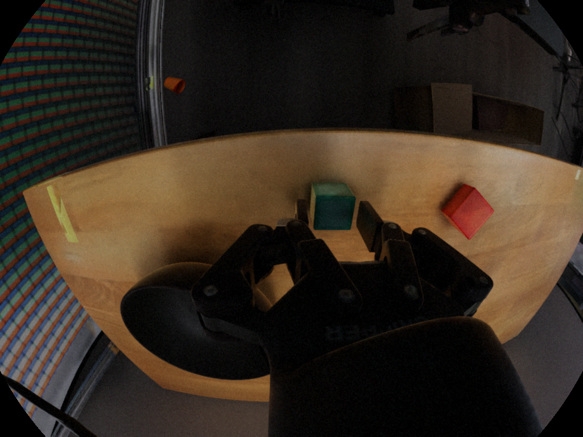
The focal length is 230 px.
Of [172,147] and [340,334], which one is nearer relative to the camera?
[340,334]

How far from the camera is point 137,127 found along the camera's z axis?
69.4 cm

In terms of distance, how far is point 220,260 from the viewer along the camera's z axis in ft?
0.30

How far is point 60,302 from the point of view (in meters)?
0.35

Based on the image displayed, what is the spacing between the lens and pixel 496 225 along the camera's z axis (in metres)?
0.20

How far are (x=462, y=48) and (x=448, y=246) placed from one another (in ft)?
3.89

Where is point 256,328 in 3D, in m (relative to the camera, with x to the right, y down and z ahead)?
(-0.012, 0.038, 0.072)

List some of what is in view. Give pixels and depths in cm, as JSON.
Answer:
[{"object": "green block", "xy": [335, 203], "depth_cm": 15.4}, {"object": "red block", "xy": [467, 210], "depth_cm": 16.2}]

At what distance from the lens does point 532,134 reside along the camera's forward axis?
22.53 inches

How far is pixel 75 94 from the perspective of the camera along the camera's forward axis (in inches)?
14.17

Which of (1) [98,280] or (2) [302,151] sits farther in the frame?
(1) [98,280]

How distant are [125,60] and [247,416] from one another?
1199 millimetres

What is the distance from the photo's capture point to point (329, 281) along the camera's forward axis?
0.253 feet

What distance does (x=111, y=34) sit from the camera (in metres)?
0.41

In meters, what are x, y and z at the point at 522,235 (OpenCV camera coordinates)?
(0.350, 0.026, 0.215)

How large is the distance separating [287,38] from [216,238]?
83.4 cm

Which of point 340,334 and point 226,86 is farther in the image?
point 226,86

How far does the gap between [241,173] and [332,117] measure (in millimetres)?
765
